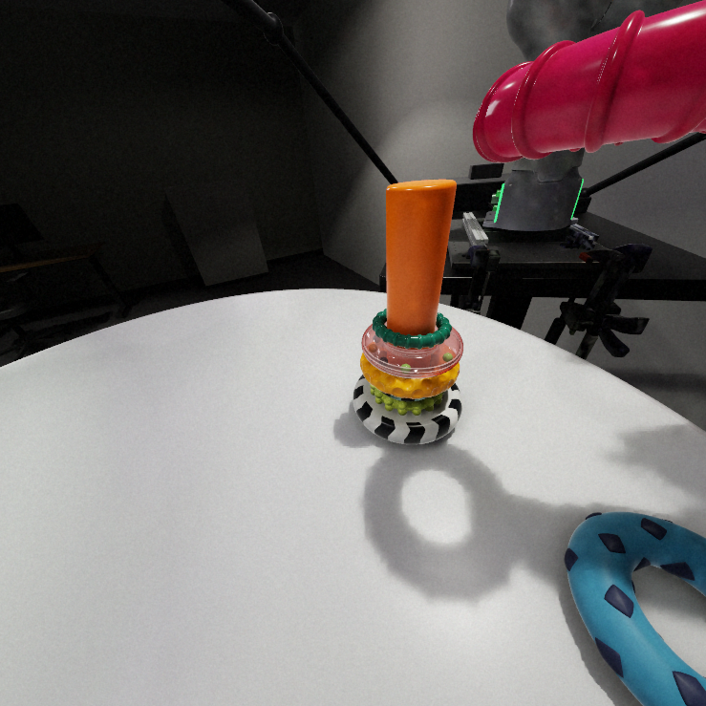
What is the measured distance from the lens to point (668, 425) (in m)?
0.23

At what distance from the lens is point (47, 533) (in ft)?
0.62

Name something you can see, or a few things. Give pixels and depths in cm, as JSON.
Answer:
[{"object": "translucent pink ring", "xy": [400, 367], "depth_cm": 19.0}, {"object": "dark green ring", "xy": [442, 335], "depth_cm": 19.4}, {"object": "blue ring", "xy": [607, 553], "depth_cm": 13.9}, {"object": "stacking toy post", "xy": [429, 206], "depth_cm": 14.6}]

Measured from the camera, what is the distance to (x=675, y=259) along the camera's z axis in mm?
514

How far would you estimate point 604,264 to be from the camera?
45.4 cm

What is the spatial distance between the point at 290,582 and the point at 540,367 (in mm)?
318

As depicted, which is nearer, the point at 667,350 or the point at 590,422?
the point at 590,422

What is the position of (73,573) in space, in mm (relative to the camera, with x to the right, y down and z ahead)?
(-191, 150, 169)

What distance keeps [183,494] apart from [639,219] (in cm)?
184.7

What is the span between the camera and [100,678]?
0.13 metres

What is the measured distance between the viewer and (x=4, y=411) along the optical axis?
304 millimetres

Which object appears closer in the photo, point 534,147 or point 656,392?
point 534,147

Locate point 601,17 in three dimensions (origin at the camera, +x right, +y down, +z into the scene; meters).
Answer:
(0.373, -0.505, 0.412)

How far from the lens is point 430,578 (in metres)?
0.16

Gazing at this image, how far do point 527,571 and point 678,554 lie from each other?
7.5cm

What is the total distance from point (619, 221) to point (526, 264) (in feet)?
4.03

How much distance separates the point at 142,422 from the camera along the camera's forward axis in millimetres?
274
